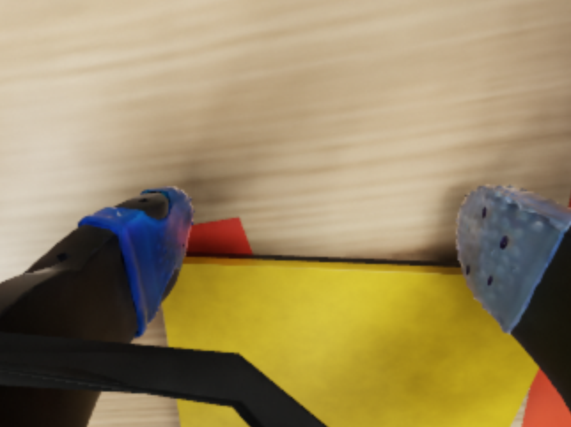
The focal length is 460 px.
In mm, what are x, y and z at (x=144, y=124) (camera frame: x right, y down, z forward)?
(-36, -22, 111)

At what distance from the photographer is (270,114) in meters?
0.110

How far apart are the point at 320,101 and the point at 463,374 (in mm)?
97

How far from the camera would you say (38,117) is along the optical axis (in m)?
0.110

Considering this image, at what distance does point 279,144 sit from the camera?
114 millimetres

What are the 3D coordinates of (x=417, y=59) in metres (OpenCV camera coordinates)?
(0.027, -0.033, 0.104)

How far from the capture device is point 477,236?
0.108m

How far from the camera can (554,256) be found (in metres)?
0.091

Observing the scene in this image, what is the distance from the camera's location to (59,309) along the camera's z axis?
0.237ft

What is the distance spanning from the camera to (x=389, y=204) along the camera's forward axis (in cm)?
12.3

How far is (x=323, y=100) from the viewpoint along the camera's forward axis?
0.108 meters

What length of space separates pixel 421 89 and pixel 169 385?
8.6 centimetres

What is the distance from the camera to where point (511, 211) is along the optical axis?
0.096 m

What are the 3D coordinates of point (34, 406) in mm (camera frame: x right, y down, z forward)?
(-39, 30, 68)
